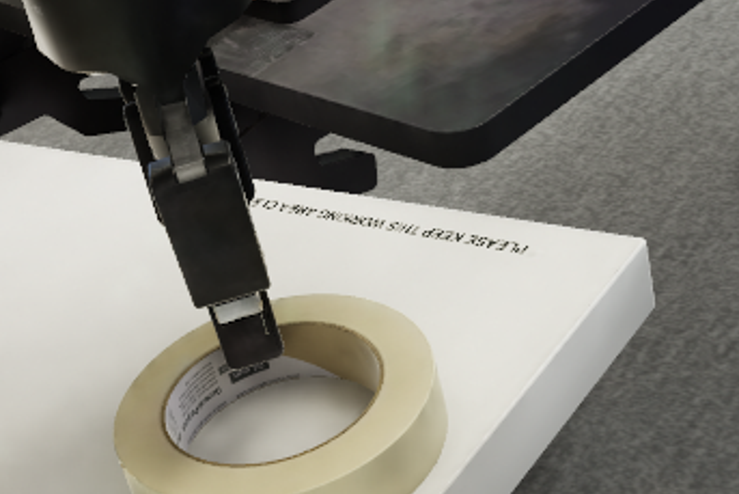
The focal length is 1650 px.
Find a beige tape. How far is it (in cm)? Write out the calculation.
Position in the image: (162, 488)
Edges: (127, 481), (439, 374)
Apparent size = sqrt((439 - 127)^2 + (481 - 374)^2) = 330 px
Physical size: about 11.2 cm
Distance = focal length * physical size / apparent size = 1650 * 11.2 / 330 = 56.0 cm
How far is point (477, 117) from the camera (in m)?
0.723
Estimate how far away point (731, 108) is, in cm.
209.1
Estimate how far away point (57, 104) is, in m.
1.055
